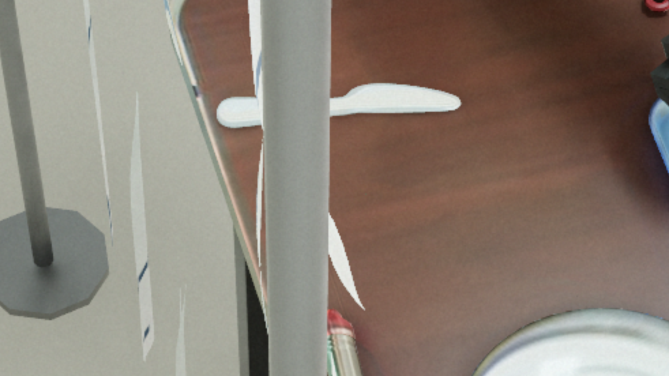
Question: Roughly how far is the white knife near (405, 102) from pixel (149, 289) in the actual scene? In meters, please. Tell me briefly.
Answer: About 0.6 m, straight-line.

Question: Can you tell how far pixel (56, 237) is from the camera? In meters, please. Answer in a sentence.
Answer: Its depth is about 2.5 m.

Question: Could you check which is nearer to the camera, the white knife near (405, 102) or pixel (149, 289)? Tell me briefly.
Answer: The white knife near (405, 102).

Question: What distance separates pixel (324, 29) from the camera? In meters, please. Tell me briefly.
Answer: Maybe 0.7 m.

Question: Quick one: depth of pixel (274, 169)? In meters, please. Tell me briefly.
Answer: Roughly 0.8 m.

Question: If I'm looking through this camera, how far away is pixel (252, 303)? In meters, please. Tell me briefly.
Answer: Around 2.0 m.

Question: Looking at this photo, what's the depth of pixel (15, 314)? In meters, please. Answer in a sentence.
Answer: That's 2.5 m.

